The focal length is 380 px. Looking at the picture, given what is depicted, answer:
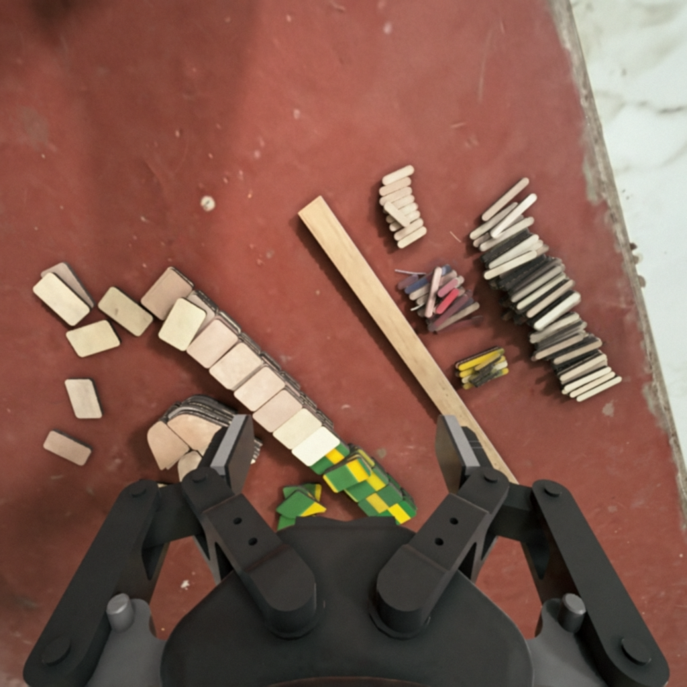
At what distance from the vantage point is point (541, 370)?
407 millimetres

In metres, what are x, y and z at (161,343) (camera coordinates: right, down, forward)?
(-0.189, 0.000, 0.395)

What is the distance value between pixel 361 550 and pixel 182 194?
1.108ft

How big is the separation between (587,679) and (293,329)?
13.18 inches

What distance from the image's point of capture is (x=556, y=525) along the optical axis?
11.3 centimetres

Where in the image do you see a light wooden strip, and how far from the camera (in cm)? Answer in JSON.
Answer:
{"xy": [450, 402], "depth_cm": 40.9}

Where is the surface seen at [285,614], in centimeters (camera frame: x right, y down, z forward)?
(-1.3, 5.9, 8.3)

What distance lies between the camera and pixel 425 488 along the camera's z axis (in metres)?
0.467

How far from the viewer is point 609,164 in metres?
0.341

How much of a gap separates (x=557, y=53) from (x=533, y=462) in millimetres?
404

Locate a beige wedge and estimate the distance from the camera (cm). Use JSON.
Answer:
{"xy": [192, 427], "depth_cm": 37.9}

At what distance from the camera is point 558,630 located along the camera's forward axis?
9.4 cm

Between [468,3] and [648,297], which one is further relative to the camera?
[648,297]

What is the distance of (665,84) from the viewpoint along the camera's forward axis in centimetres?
31.9

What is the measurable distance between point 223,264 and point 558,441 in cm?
41.6

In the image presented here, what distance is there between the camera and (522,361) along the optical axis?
40.3 cm

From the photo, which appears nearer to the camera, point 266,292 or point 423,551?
point 423,551

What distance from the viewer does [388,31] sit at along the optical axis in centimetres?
29.7

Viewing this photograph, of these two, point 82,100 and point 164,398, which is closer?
point 82,100
